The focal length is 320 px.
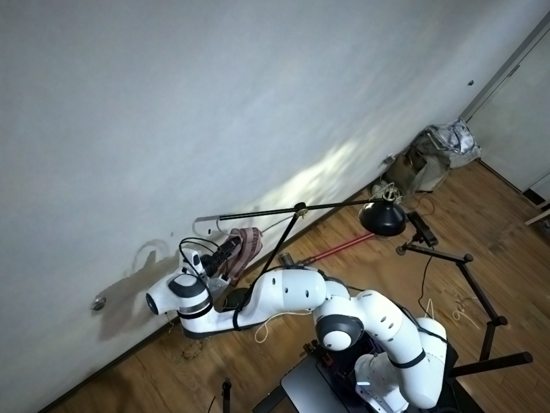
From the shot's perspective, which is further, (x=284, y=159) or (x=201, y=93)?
(x=284, y=159)

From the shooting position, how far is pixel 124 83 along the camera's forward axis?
1.974 ft

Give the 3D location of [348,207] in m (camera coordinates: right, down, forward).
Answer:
(0.664, 0.012, 2.855)

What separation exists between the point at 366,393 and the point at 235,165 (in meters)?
0.944

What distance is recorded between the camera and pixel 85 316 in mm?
1169

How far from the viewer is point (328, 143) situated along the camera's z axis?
1.534 meters

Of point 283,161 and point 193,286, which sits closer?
point 193,286

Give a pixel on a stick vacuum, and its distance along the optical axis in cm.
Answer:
[286, 256], 237.4 cm

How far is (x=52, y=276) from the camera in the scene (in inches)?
34.49

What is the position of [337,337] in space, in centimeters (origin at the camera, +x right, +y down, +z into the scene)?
(15.1, 31.8, 77.3)

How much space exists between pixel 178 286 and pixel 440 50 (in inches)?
66.79

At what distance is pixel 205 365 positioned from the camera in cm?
190.6

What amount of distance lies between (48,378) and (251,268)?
4.192 feet

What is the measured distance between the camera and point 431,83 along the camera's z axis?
1.946 meters

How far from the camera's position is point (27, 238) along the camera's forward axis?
0.717m

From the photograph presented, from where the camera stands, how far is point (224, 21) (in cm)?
64.9

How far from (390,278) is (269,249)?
3.365 feet

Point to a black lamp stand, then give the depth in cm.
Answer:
(377, 213), 134.5 cm

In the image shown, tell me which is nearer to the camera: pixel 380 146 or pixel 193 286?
pixel 193 286
